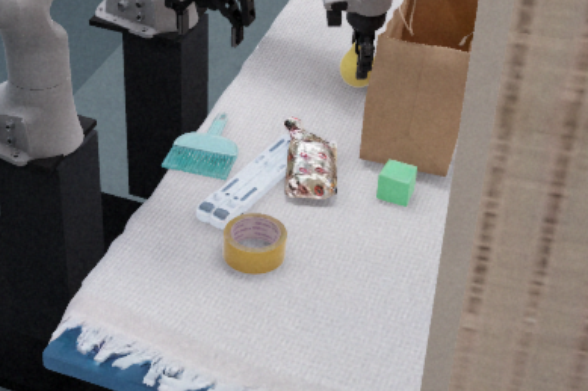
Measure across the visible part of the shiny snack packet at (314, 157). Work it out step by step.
Actual size ≈ 8.6 cm
Opposite edges: (287, 157), (336, 157)
Size in pixels = 336 − 287 = 49 px
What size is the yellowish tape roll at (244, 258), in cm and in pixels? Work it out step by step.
Actual size ≈ 9.7 cm
Opposite edges: (223, 241), (285, 246)
Size in pixels = √((285 − 223)² + (246 − 241)²) = 62 px
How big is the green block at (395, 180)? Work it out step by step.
Actual size ≈ 7.0 cm
Opposite edges: (390, 202), (401, 163)
Size in pixels = √((401 − 390)² + (202 − 163)²) = 41 px
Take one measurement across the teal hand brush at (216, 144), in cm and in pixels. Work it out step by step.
Actual size ≈ 11.3 cm
Opposite edges: (179, 137), (238, 149)
Size in pixels = √((238 − 179)² + (149 − 137)²) = 60 px
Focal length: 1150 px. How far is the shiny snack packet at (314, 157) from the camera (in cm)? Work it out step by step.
Distance from the camera = focal length × actual size / size in pixels = 1150 × 8.6 / 49 = 201.8 cm
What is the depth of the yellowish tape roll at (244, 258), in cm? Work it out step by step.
Distance from the camera = focal length × actual size / size in pixels = 1150 × 9.7 / 62 = 179.9 cm
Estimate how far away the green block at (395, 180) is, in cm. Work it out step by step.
Distance from the camera = focal length × actual size / size in pixels = 1150 × 7.0 / 41 = 196.3 cm
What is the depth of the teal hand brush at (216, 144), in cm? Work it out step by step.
Distance from the camera = focal length × actual size / size in pixels = 1150 × 11.3 / 60 = 216.6 cm
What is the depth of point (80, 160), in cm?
212.1
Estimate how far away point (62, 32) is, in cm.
198.9
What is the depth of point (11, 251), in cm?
221.7
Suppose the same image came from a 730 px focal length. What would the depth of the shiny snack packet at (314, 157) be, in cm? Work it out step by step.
Distance from the camera = focal length × actual size / size in pixels = 730 × 8.6 / 49 = 128.1 cm
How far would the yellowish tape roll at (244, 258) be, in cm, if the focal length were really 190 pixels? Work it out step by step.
Distance from the camera = focal length × actual size / size in pixels = 190 × 9.7 / 62 = 29.7 cm
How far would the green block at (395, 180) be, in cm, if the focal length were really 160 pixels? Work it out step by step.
Distance from the camera = focal length × actual size / size in pixels = 160 × 7.0 / 41 = 27.3 cm
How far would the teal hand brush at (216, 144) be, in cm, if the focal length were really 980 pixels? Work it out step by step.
Distance from the camera = focal length × actual size / size in pixels = 980 × 11.3 / 60 = 184.6 cm
